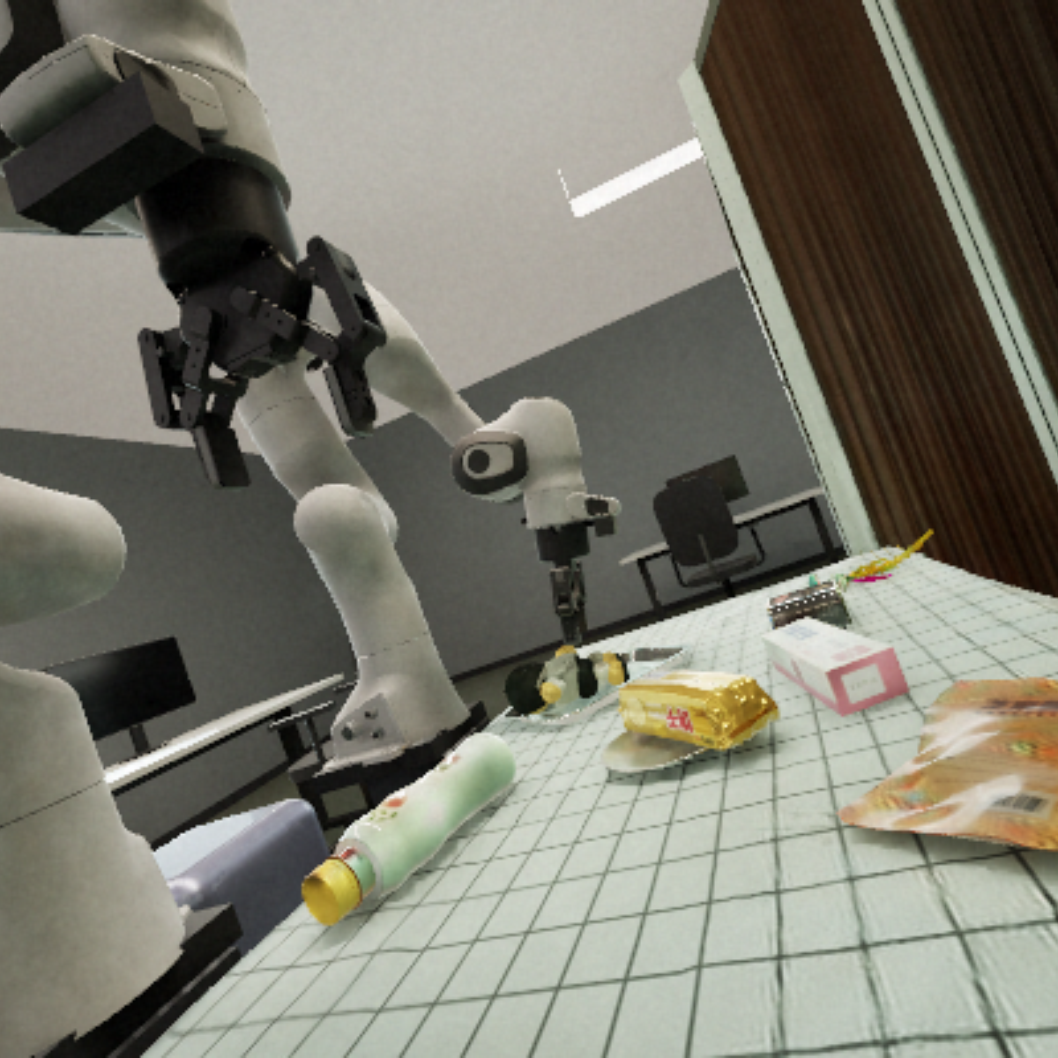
> I'd like to know the width of the biscuit packet. Tell me briefly.
Probably around 65mm.
> Determine whether the biscuit packet or the plush toy is closer to the camera. Tell me briefly.
Closer: the biscuit packet
> How far from the camera would you say the bottle at (458, 792) is? Tell me briefly.
Depth: 530mm.
> How far away does the toothpaste box sit from the point where this was shot? Tell me briefly.
The depth is 492mm.
